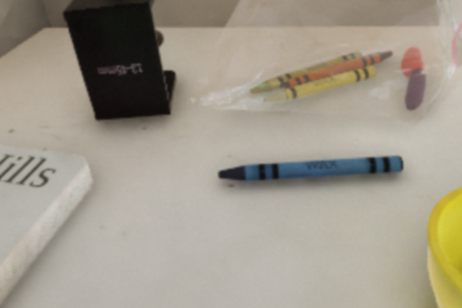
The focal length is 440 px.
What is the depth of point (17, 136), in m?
0.269
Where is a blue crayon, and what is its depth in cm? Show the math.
Position in the image: (379, 167)
Endpoints: (218, 174), (403, 163)
Span in pixels = √((403 - 218)² + (174 - 163)²) = 185 px
True span ≈ 8.5 cm
Distance from the camera = focal length × true span / span in pixels = 440 × 8.5 / 185 = 20.2 cm
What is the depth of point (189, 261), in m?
0.176
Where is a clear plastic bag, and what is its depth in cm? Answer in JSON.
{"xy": [312, 27], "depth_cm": 23.1}
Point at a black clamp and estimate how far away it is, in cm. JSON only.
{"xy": [108, 15], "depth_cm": 23.3}
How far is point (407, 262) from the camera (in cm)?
16.6
